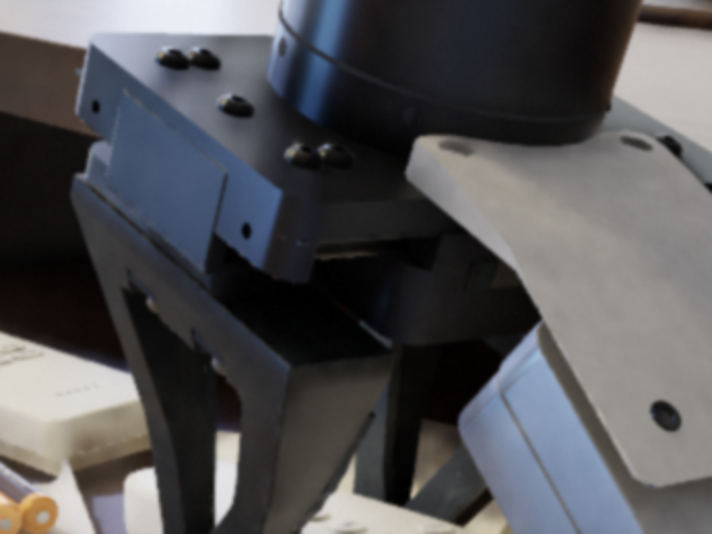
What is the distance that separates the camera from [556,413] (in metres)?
0.25

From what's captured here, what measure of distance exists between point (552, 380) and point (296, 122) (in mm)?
65

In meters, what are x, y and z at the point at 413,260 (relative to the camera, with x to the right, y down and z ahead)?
(0.009, -0.001, 0.277)

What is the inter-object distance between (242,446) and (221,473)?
0.08 metres

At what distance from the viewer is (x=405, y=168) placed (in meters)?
0.28

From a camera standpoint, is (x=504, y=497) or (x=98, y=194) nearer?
(x=504, y=497)

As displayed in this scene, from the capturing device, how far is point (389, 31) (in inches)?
10.82

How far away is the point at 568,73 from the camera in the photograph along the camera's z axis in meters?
0.28

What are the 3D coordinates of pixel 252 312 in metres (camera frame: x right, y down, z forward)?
(-0.016, 0.007, 0.279)

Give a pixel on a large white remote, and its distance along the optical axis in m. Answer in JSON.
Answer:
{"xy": [81, 427], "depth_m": 0.515}

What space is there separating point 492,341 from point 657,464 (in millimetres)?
95

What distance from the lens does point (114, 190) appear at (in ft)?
0.95

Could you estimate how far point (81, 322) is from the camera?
2.271 feet

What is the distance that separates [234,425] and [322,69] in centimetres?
30.8

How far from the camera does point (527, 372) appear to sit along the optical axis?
0.25 m

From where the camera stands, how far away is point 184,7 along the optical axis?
663 millimetres
